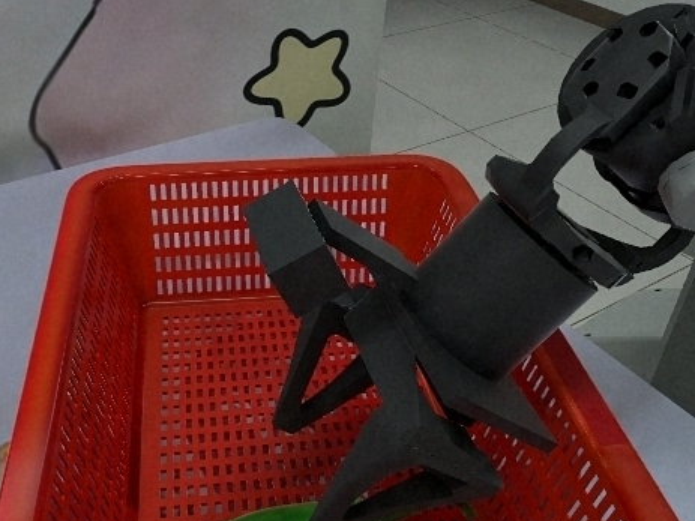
Estimate how far the spot at (137, 260) lies from the spot at (330, 344) in the physical scene. Measure in centimeters. No need to be exact. Format: JSON

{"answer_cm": 15}

Say which is nearer to the lens: the spot at (637, 484) or the spot at (330, 344). Format: JSON

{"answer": "spot at (637, 484)"}

how far between the spot at (35, 505) and the spot at (323, 515)
Measure in centimeters. No need to be exact. Format: JSON

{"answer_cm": 12}

